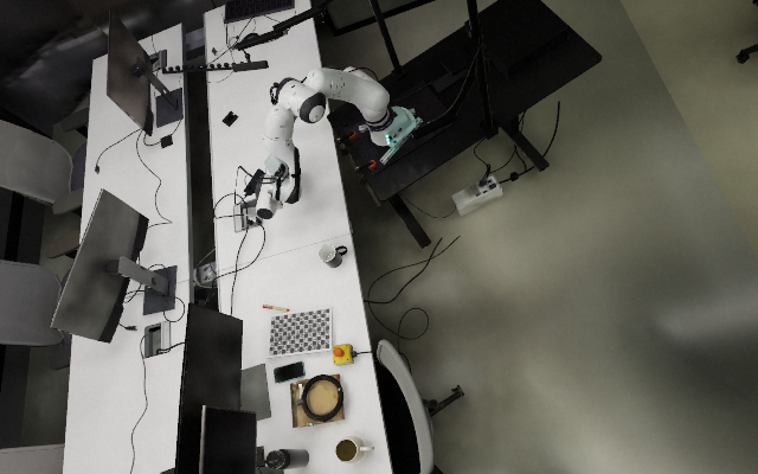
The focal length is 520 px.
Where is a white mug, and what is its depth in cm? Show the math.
Pixel: (353, 449)
Edge pixels: (338, 460), (362, 439)
Span in the image = sqrt((362 - 338)^2 + (460 - 439)^2) = 32 px
Actual span: about 11.3 cm
Distance = focal length * actual span / span in the image = 520 * 11.3 / 32 = 183.6 cm
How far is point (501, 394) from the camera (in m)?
2.640
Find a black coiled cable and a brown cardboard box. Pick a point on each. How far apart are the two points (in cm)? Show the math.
Black coiled cable: at (301, 399), depth: about 209.3 cm
Brown cardboard box: at (322, 394), depth: about 209.4 cm
Difference in the image plane: about 9.0 cm
Depth difference = 209.4 - 209.3 = 0.1 cm
Total distance = sqrt(difference in the image plane^2 + depth difference^2) = sqrt(9.0^2 + 0.1^2) = 9.0 cm
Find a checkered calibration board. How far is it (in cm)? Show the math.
Pixel: (306, 331)
Edge pixels: (267, 336), (332, 328)
Span in the image = sqrt((332 - 267)^2 + (336 - 328)^2) = 65 px
Actual span: about 30.1 cm
Distance = focal length * actual span / span in the image = 520 * 30.1 / 65 = 240.8 cm
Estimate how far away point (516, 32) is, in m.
2.397
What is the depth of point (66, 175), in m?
3.352
